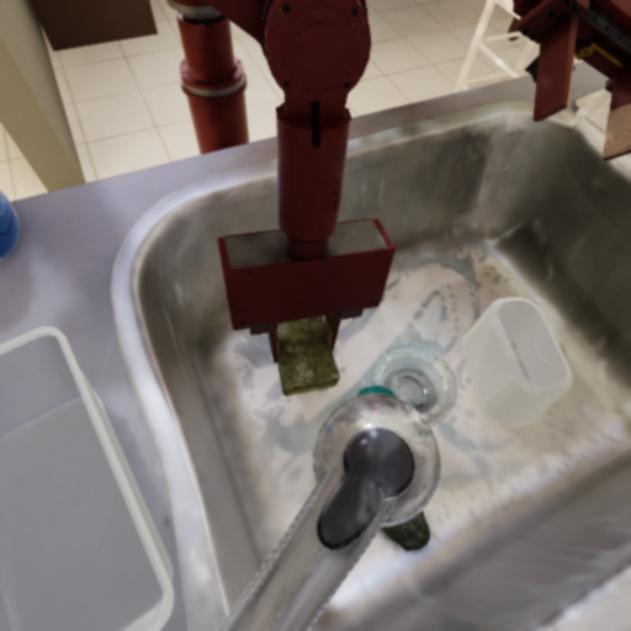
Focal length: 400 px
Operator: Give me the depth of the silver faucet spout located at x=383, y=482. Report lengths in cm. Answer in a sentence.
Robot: The camera is 15.1 cm from the silver faucet spout located at x=383, y=482.
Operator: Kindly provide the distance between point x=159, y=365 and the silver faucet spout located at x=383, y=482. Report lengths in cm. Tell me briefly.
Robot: Just about 23.8 cm.
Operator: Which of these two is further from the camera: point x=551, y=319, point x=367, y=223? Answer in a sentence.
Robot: I'd go with point x=551, y=319.
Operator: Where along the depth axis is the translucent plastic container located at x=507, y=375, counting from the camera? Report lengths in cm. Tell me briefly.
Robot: About 46.7 cm from the camera.
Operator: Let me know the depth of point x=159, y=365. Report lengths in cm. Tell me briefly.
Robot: Maybe 33.1 cm.
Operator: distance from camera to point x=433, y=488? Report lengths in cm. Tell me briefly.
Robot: Somewhere near 16.0 cm.
